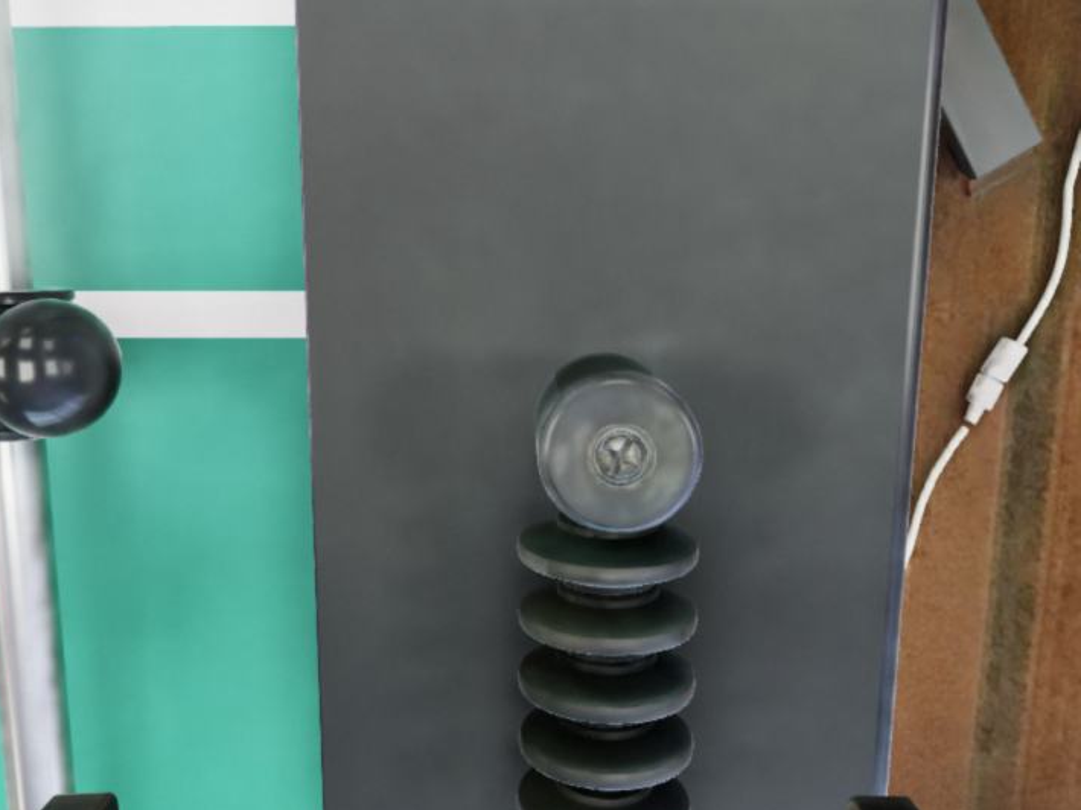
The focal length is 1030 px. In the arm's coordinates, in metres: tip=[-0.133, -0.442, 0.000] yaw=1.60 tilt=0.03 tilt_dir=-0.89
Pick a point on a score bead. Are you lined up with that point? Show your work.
Score bead: at (573, 751)
Going straight down, the gripper lands at: (493, 612)
Error right in the picture ≈ 0.015 m
Error up in the picture ≈ -0.014 m
Picture right, in the arm's axes = (cos(yaw), sin(yaw)) = (cos(1.60), sin(1.60)) = (-0.029, 1.000)
Picture up, in the arm's axes = (-sin(yaw), cos(yaw)) = (-1.000, -0.029)
Move = error right × picture right + error up × picture up = 0.015 × (-0.029, 1.000) + (-0.014) × (-1.000, -0.029) = (0.014, 0.015) m
Goal = tip + move = (-0.133, -0.442) + (0.014, 0.015) = (-0.119, -0.427) m
Length of the move = √(0.014² + 0.015²) = 0.021 m
Lined up (within 0.02 m)? 0.021 ≥ 0.02, so no
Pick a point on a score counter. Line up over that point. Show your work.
Score counter: at (638, 448)
Going straight down, the gripper lands at: (493, 612)
Error right in the picture ≈ 0.024 m
Error up in the picture ≈ 0.040 m
Picture right, in the arm's axes = (cos(yaw), sin(yaw)) = (cos(1.60), sin(1.60)) = (-0.029, 1.000)
Picture up, in the arm's axes = (-sin(yaw), cos(yaw)) = (-1.000, -0.029)
Move = error right × picture right + error up × picture up = 0.024 × (-0.029, 1.000) + 0.040 × (-1.000, -0.029) = (-0.041, 0.023) m
Goal = tip + move = (-0.133, -0.442) + (-0.041, 0.023) = (-0.174, -0.419) m
Length of the move = √((-0.041)² + 0.023²) = 0.047 m
Lined up already (within 0.02 m)? 0.047 ≥ 0.02, so no
